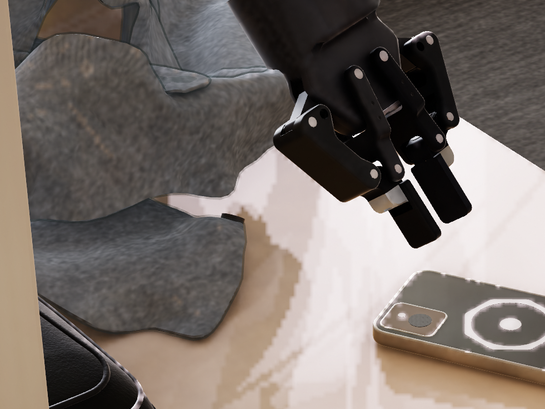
As the crow flies, the grey phone at pixel x=525, y=321 to the spot at x=468, y=116 is 1.8 m.
Measured in 3D, the distance from the spot at x=430, y=343 to the spot at x=265, y=368 is 0.1 m.
The z-distance from the camera to the grey phone at pixel x=525, y=321 is 1.4 m.
In camera coordinates, the spot at x=185, y=195 has a depth of 1.6 m.
Along the camera's viewing axis, the spot at x=468, y=116 is 3.1 m out.
Along the camera's viewing axis, the spot at x=265, y=368 is 1.4 m out.
